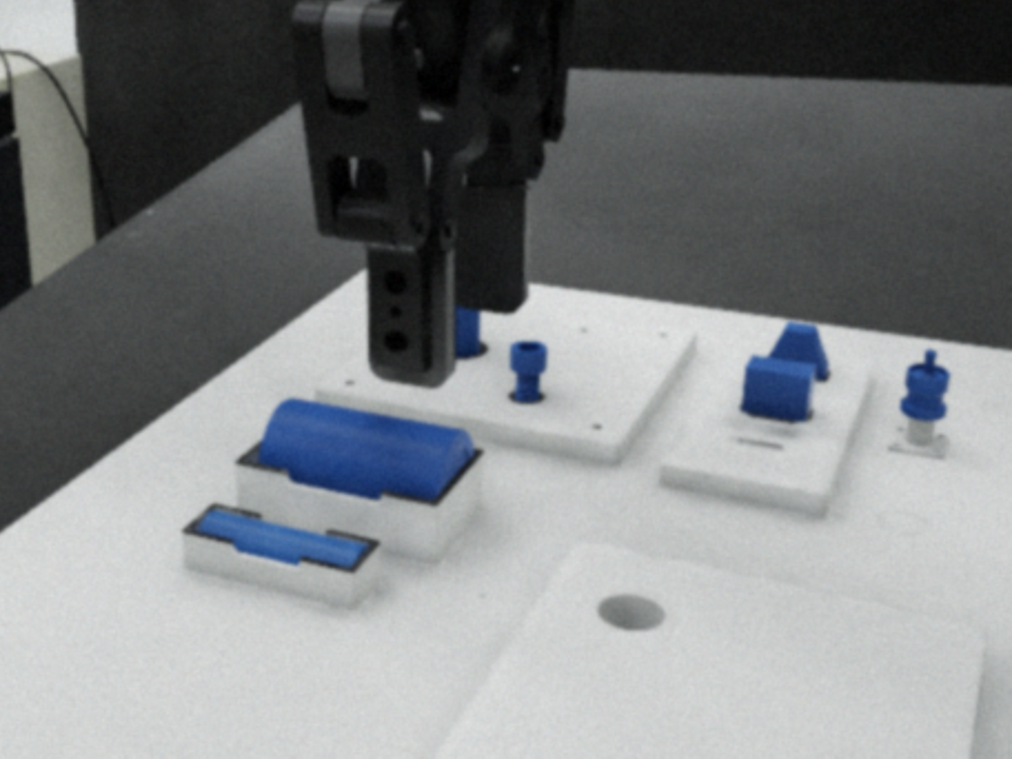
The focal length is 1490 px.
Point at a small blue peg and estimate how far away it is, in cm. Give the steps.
Pixel: (524, 365)
Edge pixels: (529, 341), (529, 401)
Size in pixels = 401 - 341 = 60 px
Real size ≈ 2.1 cm
Depth = focal length * real size / size in pixels = 1490 * 2.1 / 60 = 52.1 cm
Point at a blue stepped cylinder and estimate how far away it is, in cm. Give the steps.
Pixel: (930, 391)
Edge pixels: (921, 420), (934, 351)
Size in pixels = sqrt((934 - 921)^2 + (420 - 351)^2) = 70 px
Real size ≈ 2.3 cm
Depth = focal length * real size / size in pixels = 1490 * 2.3 / 70 = 49.0 cm
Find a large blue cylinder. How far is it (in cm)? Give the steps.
Pixel: (316, 444)
Edge pixels: (264, 436), (457, 471)
Size in pixels = sqrt((457 - 264)^2 + (471 - 436)^2) = 196 px
Real size ≈ 5.9 cm
Depth = focal length * real size / size in pixels = 1490 * 5.9 / 196 = 44.9 cm
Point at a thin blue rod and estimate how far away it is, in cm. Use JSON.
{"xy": [285, 540], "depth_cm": 41.8}
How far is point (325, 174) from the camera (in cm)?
34.6
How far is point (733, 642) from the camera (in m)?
0.367
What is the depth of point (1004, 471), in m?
0.478
